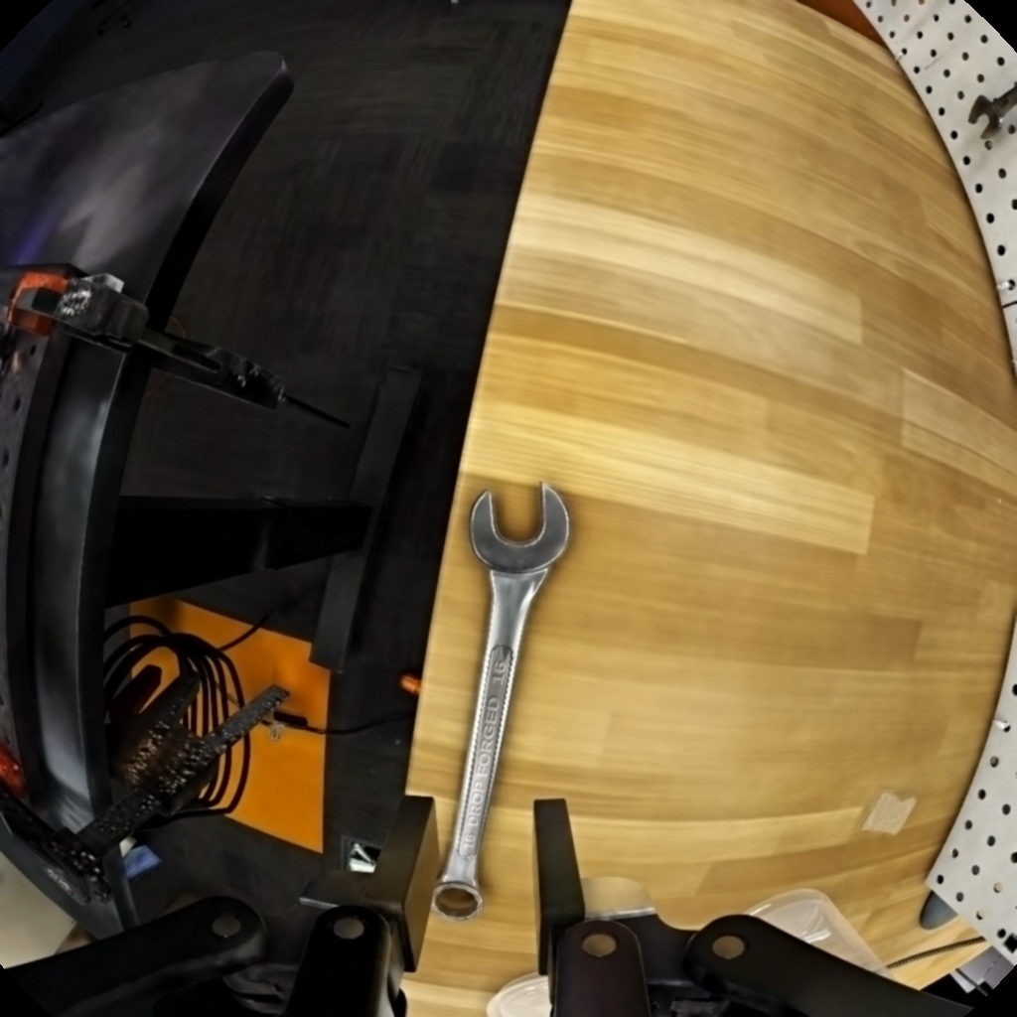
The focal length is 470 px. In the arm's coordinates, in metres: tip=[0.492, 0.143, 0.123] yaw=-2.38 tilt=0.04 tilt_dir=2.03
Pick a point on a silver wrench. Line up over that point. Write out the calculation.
Silver wrench: at (527, 563)
Where the gripper would land: (496, 708)
Error right in the picture ~ 0.011 m
Error up in the picture ~ 0.055 m
Picture right, in the arm's axes = (cos(yaw), sin(yaw)) = (cos(-2.38), sin(-2.38)) = (-0.724, -0.690)
Picture up, in the arm's axes = (-sin(yaw), cos(yaw)) = (0.690, -0.724)
Move = error right * picture right + error up * picture up = 0.011 * (-0.724, -0.690) + 0.055 * (0.690, -0.724) = (0.030, -0.047) m
New position = tip + move = (0.492, 0.143) + (0.030, -0.047) = (0.522, 0.096) m
Distance to move = sqrt(0.030**2 + (-0.047)**2) = 0.056 m
Lined up before the move (within 0.02 m)? 0.056 >= 0.02, so no
